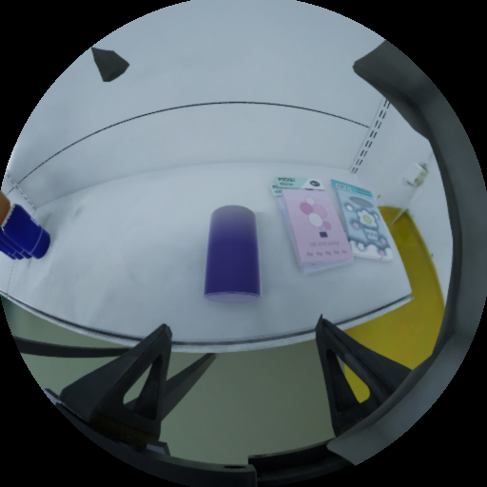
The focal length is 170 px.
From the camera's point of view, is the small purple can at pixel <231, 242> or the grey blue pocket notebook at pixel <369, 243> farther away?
the grey blue pocket notebook
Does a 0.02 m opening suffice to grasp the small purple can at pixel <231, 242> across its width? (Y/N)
N
